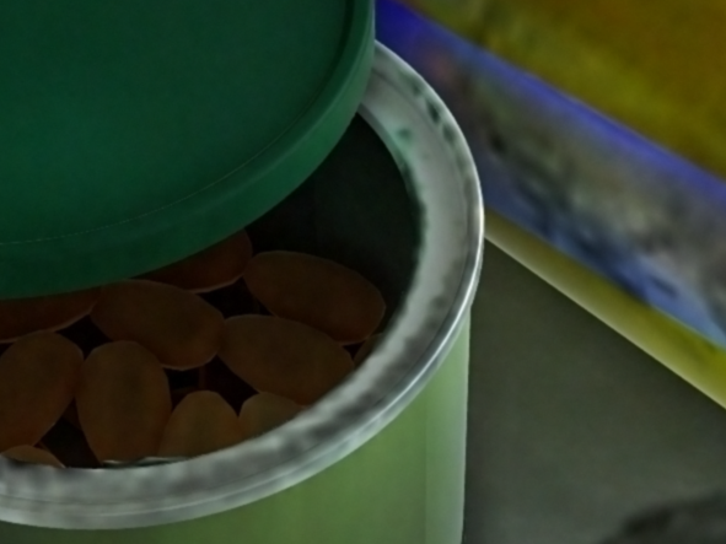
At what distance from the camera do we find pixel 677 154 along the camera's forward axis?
0.820ft

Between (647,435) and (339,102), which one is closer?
(339,102)

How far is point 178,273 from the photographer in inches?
11.33

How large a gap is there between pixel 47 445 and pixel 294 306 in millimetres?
43

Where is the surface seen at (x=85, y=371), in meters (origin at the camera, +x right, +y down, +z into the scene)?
(-0.038, 0.013, 0.275)

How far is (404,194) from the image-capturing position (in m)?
0.27

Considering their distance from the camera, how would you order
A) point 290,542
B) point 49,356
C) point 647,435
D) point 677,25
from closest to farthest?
point 290,542
point 677,25
point 49,356
point 647,435

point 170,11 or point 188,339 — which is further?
point 188,339

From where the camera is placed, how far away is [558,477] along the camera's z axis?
0.29 meters

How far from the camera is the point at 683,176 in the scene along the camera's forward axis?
0.820ft

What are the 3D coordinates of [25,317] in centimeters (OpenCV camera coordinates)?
(-4.7, 0.6, 28.2)

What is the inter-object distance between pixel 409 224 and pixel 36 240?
6.1 cm

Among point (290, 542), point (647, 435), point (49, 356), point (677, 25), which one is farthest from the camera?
point (647, 435)

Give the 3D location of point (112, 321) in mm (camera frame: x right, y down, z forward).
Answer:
(-35, 7, 283)

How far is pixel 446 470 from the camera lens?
0.823 ft

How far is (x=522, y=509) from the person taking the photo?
0.29 m

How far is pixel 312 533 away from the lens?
8.97 inches

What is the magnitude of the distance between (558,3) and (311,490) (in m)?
0.07

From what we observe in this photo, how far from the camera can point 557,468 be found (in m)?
0.29

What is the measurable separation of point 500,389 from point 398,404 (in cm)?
8.2

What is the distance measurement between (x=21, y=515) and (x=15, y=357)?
6.5 cm

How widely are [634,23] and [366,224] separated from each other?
0.169ft

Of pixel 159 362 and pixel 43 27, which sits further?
pixel 159 362
